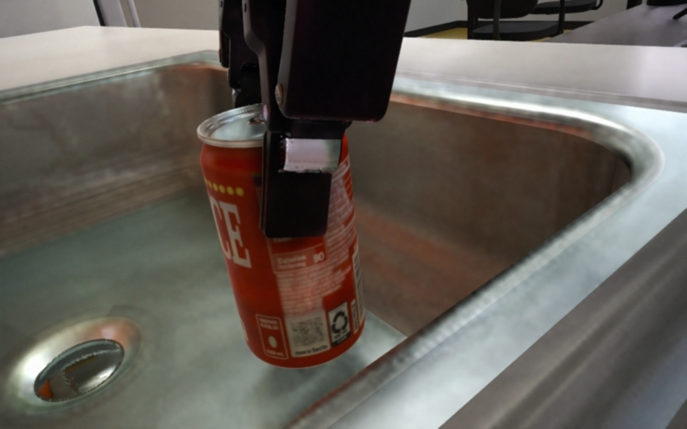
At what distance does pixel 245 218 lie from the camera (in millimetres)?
165

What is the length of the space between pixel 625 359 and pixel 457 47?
1.019ft

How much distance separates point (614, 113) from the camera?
0.17 metres

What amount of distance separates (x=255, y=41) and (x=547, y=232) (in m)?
0.14

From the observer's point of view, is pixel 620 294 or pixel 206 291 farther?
pixel 206 291

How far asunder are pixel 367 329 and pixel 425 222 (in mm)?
66

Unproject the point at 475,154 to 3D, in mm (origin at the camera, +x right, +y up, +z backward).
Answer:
(61, 28, -218)

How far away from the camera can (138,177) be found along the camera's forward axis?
0.44m

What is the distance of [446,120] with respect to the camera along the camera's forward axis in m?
0.23

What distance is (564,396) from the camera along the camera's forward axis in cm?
6.5

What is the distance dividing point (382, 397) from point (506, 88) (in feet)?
0.61

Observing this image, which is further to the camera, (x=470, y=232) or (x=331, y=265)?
(x=470, y=232)

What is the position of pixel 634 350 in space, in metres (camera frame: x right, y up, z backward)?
(0.044, -0.021, -0.071)

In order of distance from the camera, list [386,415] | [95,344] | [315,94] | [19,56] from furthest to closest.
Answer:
[19,56] → [95,344] → [315,94] → [386,415]

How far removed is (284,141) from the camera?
13.5 cm

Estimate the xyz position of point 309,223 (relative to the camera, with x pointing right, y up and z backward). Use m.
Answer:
(-0.011, -0.003, -0.158)

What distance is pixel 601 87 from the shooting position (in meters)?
0.21

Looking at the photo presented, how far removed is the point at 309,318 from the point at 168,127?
0.34m

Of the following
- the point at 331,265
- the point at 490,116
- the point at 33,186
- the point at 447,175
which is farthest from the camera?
the point at 33,186

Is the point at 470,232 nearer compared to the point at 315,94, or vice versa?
the point at 315,94

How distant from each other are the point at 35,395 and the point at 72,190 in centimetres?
22.0

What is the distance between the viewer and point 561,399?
2.56 inches

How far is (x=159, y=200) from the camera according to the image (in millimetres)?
429
